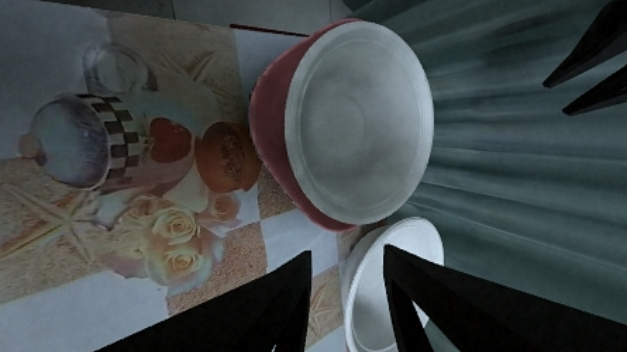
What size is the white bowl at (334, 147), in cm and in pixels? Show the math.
Real span ≈ 13.2 cm
Opposite edges: (359, 21), (359, 225)
Apparent span = 225 - 21 = 204 px
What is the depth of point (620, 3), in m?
0.186
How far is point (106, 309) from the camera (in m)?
0.134
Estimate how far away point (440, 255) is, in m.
0.257
